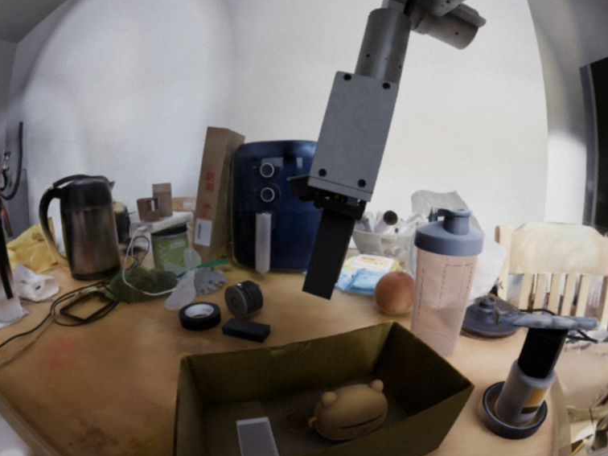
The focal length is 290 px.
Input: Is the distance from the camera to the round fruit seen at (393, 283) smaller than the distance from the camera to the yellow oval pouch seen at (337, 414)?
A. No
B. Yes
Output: A. No
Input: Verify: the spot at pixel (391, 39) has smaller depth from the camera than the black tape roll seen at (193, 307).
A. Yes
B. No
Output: A. Yes
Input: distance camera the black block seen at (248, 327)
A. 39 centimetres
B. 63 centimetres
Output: A. 39 centimetres
